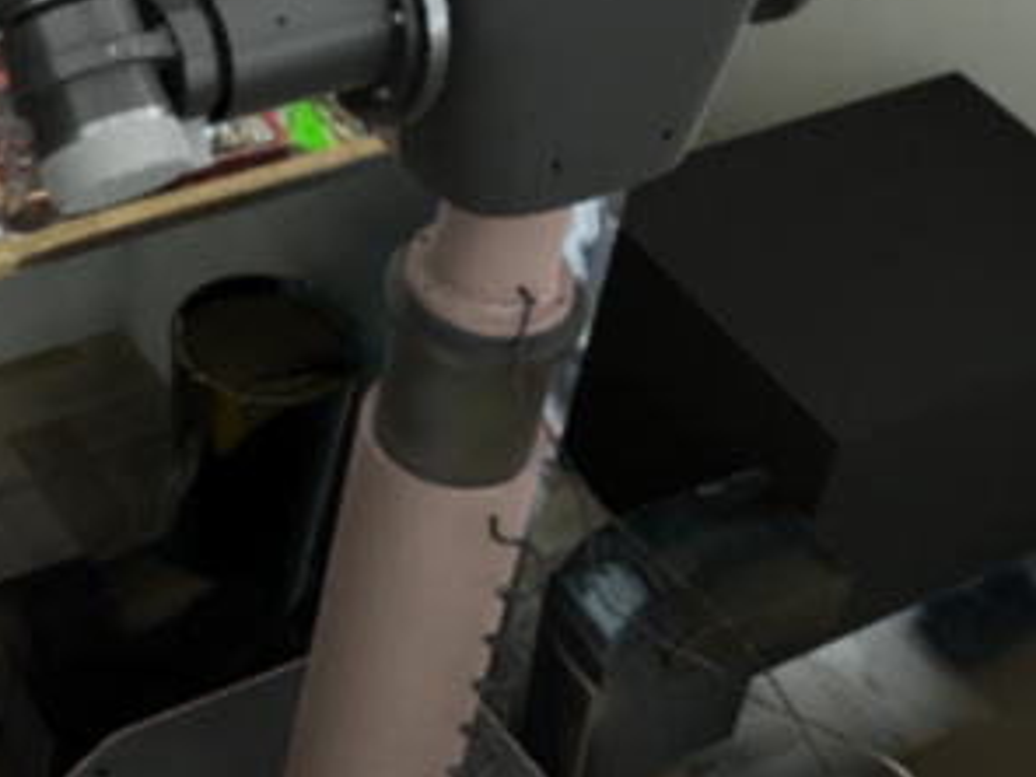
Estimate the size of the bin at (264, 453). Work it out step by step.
True size: about 33.8 cm
Edges: (206, 562), (284, 276)
Size in pixels = sqrt((284 - 206)^2 + (562 - 276)^2) = 296 px
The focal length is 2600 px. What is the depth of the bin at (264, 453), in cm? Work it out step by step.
Distance from the camera = focal length * true size / size in pixels = 2600 * 33.8 / 296 = 296.9 cm
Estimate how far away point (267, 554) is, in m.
2.960
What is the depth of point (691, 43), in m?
1.855
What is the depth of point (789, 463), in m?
2.967
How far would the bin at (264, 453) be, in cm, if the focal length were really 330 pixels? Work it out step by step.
Distance from the camera = focal length * true size / size in pixels = 330 * 33.8 / 296 = 37.7 cm
